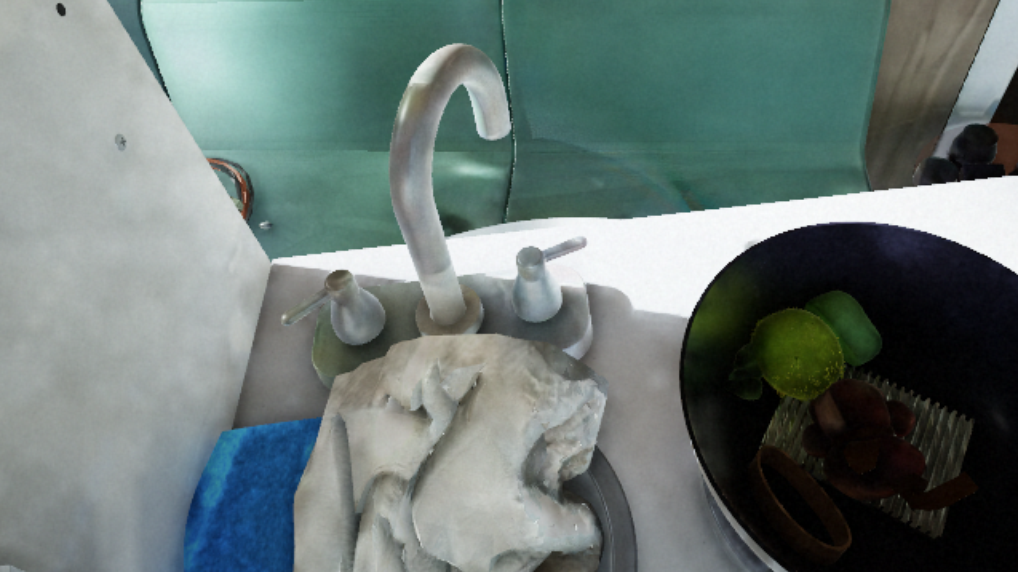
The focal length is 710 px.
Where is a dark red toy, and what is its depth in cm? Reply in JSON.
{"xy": [871, 462], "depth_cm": 27.8}
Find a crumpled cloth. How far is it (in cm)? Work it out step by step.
Location: (472, 480)
Opposite edges: (297, 486), (576, 494)
Span in the image = √((576 - 297)² + (494 - 486)²) = 279 px
Physical span ≈ 13.3 cm
Depth = focal length · physical span / span in the image = 710 · 13.3 / 279 = 33.8 cm
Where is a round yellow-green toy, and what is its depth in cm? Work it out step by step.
Location: (806, 339)
Opposite edges: (735, 394), (862, 309)
Span in the image = √((862 - 735)² + (394 - 309)²) = 153 px
Physical span ≈ 7.3 cm
Depth = focal length · physical span / span in the image = 710 · 7.3 / 153 = 33.9 cm
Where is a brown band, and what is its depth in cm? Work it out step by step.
Location: (812, 553)
Opposite edges: (774, 528), (818, 484)
Span in the image = √((818 - 774)² + (528 - 484)²) = 62 px
Physical span ≈ 2.7 cm
Depth = focal length · physical span / span in the image = 710 · 2.7 / 62 = 30.9 cm
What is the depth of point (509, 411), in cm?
32.3
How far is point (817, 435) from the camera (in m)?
0.306
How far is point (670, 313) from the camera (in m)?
0.415
